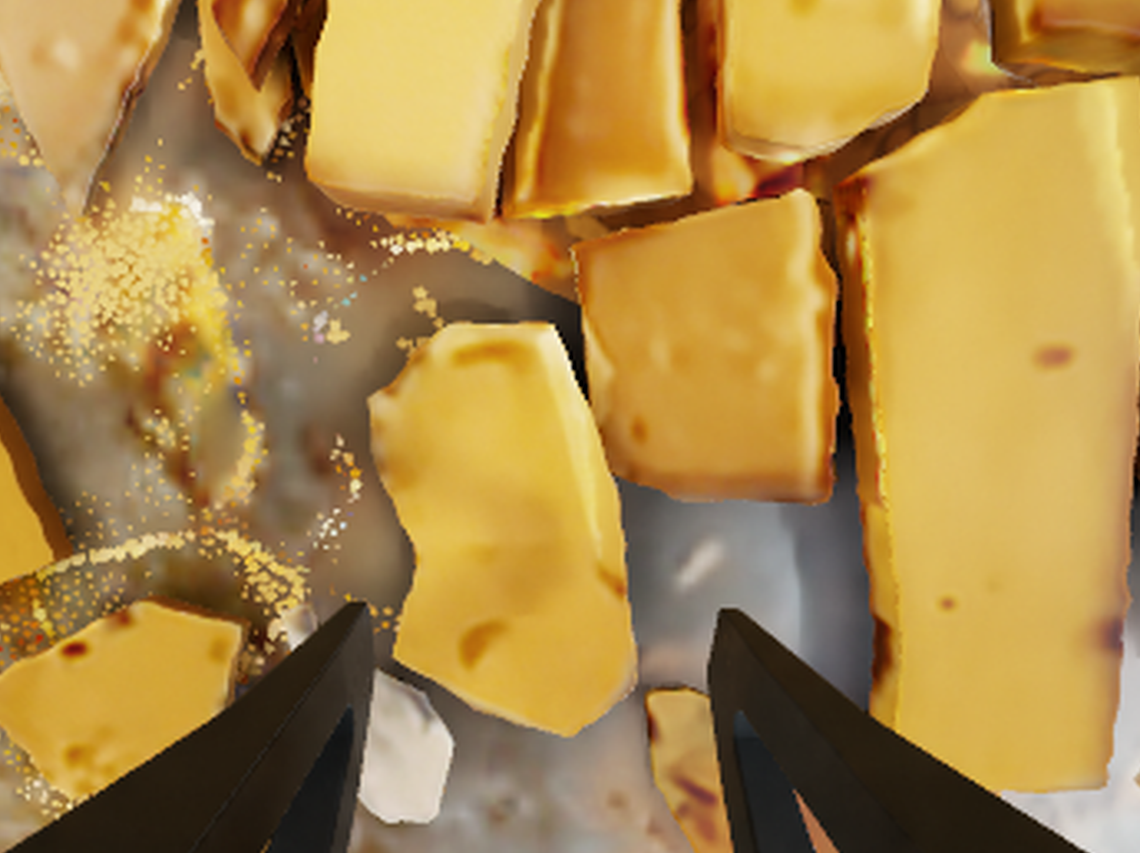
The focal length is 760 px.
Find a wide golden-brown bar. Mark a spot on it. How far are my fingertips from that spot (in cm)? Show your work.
Where the fingertips would meet: pixel (543, 637), depth ≈ 11.5 cm
Wide golden-brown bar: pixel (1029, 216), depth ≈ 12.6 cm
Forward = object depth - fingertip depth = 12.6 - 11.5 = 1.1 cm
Right of the fingertips ≈ 8.0 cm
Down from the fingertips ≈ -6.7 cm
Distance = sqrt(forward^2 + right^2 + down^2) = sqrt(1.1^2 + 8.0^2 + (-6.7)^2) = 10.5 cm
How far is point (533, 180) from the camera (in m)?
0.139
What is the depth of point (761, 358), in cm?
12.5
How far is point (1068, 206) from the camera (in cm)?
12.5
